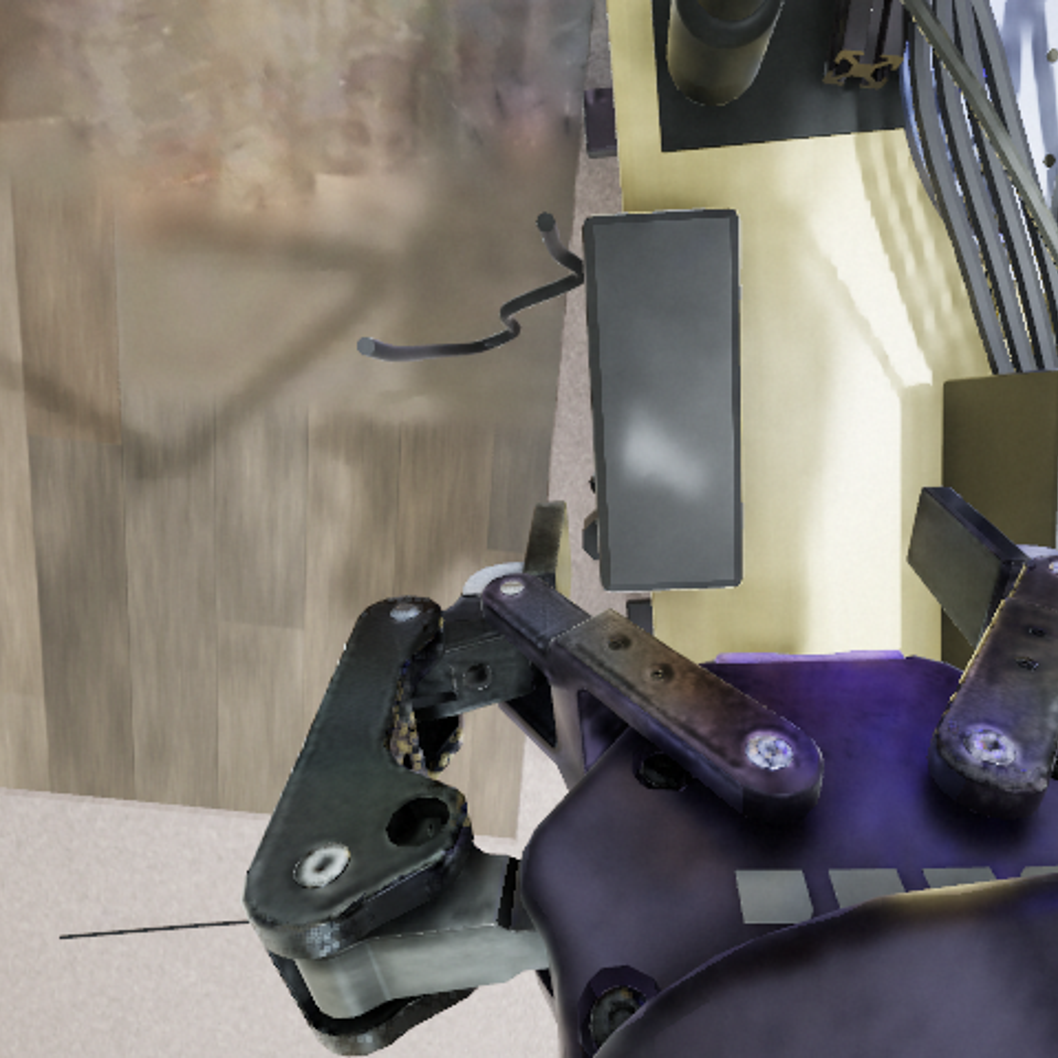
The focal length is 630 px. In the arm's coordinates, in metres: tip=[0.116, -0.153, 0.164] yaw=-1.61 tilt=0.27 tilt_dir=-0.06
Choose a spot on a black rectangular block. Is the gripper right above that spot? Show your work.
Black rectangular block: at (675, 490)
Going straight down, the gripper lands at: (686, 474)
Error right in the picture ≈ -0.005 m
Error up in the picture ≈ -0.007 m
Picture right, in the arm's axes = (cos(yaw), sin(yaw)) = (cos(-1.61), sin(-1.61)) = (-0.039, -0.999)
Picture up, in the arm's axes = (-sin(yaw), cos(yaw)) = (0.999, -0.039)
Move = error right × picture right + error up × picture up = -0.005 × (-0.039, -0.999) + (-0.007) × (0.999, -0.039) = (-0.007, 0.005) m
New position = tip + move = (0.116, -0.153) + (-0.007, 0.005) = (0.109, -0.148) m
Distance to move = √((-0.007)² + 0.005²) = 0.009 m
Lined up (within 0.02 m)? 0.009 < 0.02, so yes
